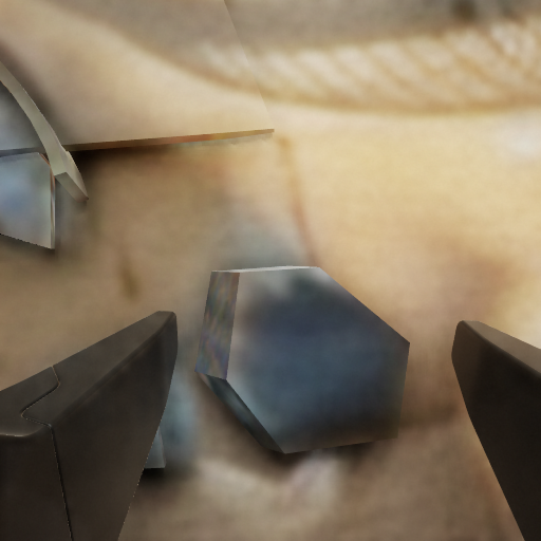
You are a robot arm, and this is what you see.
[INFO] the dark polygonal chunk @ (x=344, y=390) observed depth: 4.2 inches
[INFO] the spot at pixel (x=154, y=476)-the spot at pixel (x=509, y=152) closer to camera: The spot at pixel (x=154, y=476)
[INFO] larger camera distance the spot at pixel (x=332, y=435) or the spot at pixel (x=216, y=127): The spot at pixel (x=216, y=127)
